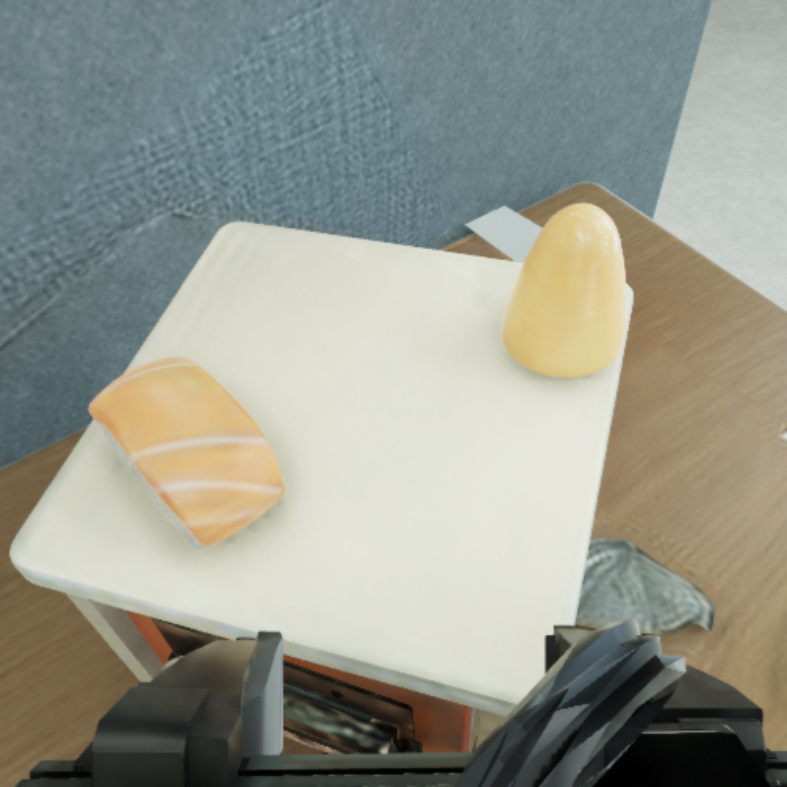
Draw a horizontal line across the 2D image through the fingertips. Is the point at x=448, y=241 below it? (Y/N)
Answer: N
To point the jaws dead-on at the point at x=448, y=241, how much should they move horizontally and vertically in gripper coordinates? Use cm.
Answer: right by 2.9 / up by 15.0
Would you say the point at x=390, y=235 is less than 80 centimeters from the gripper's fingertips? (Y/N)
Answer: Y
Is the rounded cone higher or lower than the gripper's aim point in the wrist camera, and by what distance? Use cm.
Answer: up by 8.9
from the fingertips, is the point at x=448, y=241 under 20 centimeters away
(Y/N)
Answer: N
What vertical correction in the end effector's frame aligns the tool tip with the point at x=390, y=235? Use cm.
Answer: up by 14.7
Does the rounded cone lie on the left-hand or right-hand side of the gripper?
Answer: right
